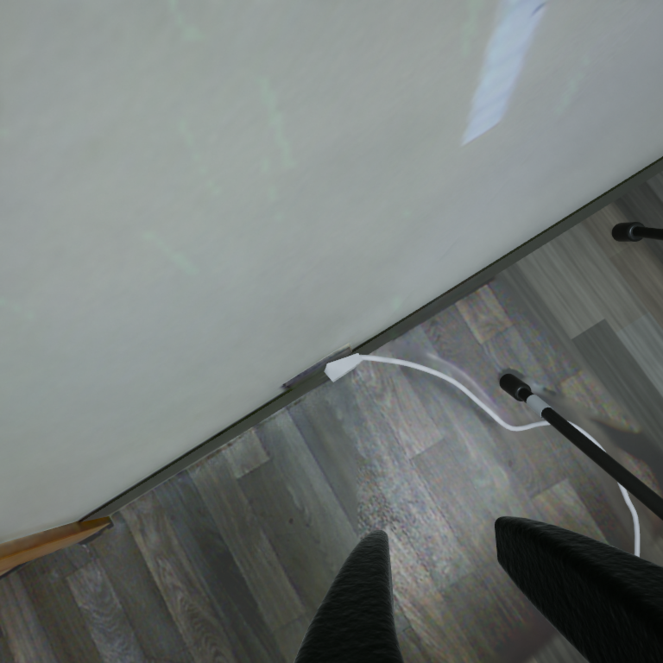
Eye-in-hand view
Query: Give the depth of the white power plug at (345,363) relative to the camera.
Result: Looks like 835 mm.
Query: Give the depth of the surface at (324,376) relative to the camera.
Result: Looks like 949 mm.
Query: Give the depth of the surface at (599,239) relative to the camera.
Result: Looks like 989 mm.
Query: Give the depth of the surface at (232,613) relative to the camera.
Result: Looks like 941 mm.
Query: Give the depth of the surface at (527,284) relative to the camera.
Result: Looks like 988 mm.
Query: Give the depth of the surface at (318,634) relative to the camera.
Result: Looks like 95 mm.
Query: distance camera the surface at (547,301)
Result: Maybe 979 mm.
